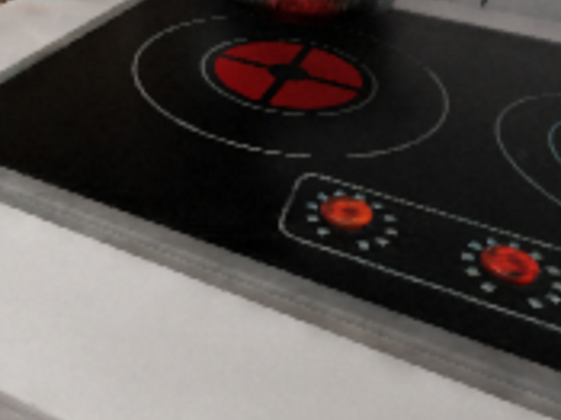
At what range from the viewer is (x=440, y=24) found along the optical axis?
0.916 ft

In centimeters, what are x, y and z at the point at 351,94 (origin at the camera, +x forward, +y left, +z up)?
(21.3, -2.1, 3.9)

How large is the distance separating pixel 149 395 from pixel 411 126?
12.3 centimetres

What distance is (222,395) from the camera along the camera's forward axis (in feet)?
0.38

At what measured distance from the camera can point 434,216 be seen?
0.17 metres

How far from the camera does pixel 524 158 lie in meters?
0.20

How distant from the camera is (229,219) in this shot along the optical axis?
5.94 inches

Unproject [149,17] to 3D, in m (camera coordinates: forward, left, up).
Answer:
(0.245, 0.054, 0.078)

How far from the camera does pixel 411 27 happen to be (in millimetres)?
272

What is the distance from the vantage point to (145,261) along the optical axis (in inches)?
5.53

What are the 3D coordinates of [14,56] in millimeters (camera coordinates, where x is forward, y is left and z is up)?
(211, 97, 56)

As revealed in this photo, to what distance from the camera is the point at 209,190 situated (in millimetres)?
159

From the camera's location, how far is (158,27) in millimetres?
238
